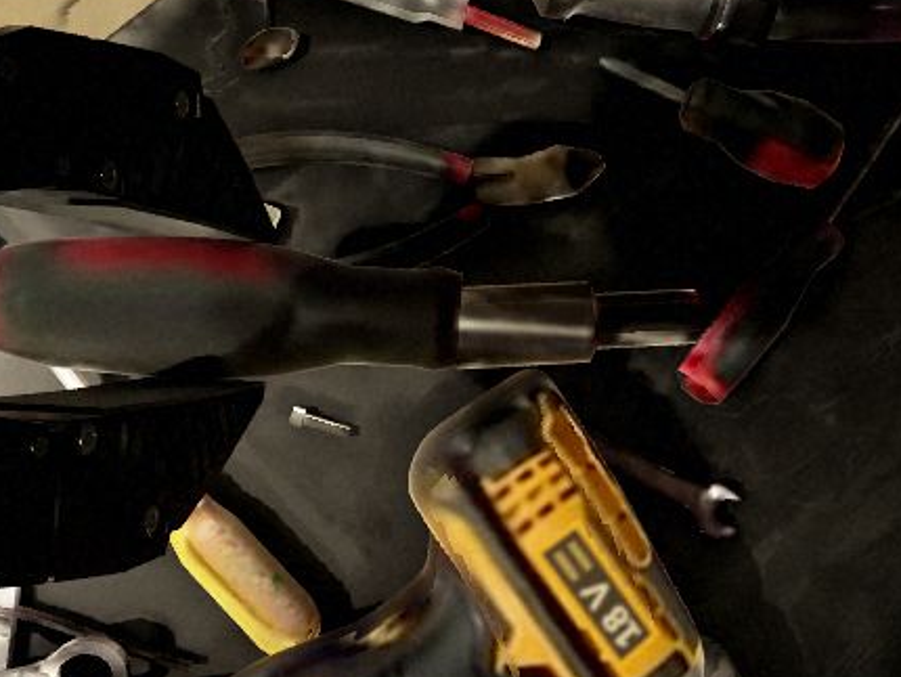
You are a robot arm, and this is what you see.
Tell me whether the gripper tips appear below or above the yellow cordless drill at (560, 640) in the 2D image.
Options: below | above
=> above
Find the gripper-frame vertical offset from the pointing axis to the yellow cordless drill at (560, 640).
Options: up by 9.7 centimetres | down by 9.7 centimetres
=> down by 9.7 centimetres
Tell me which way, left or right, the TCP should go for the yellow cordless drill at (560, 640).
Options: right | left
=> right
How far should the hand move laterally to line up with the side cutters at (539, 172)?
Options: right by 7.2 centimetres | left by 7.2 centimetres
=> right by 7.2 centimetres
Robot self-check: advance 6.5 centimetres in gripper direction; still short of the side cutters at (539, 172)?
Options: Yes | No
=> Yes
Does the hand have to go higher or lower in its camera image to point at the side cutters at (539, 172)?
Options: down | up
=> up
